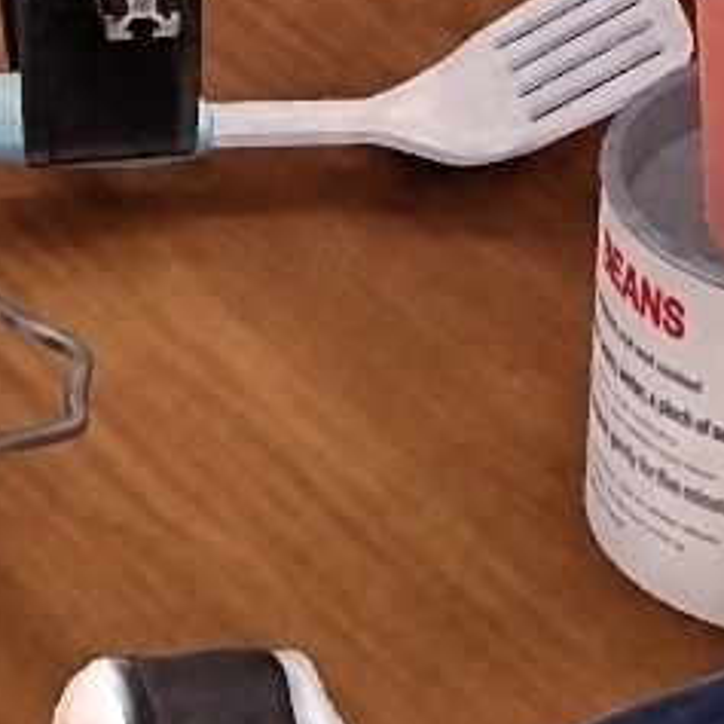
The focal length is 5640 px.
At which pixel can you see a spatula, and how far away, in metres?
[413, 117], 0.835 metres

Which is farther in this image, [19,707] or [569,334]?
[569,334]

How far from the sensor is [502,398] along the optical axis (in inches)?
31.34

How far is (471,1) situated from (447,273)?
77mm

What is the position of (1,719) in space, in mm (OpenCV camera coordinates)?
(-47, 47, 734)

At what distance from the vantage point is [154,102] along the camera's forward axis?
0.805m

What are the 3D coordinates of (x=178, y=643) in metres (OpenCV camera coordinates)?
(-0.024, 0.037, 0.748)

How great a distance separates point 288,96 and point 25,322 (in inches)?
4.95

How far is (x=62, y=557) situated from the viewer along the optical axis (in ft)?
2.504

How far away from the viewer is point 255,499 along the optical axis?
77.5 cm

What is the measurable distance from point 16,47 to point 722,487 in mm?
145

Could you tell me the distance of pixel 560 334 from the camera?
810 millimetres

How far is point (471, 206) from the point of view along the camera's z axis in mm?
837

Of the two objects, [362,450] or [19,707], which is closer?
[19,707]

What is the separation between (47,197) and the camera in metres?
0.837

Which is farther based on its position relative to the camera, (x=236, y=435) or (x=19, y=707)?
(x=236, y=435)

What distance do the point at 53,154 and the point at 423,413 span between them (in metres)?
0.066

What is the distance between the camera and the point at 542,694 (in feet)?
2.428
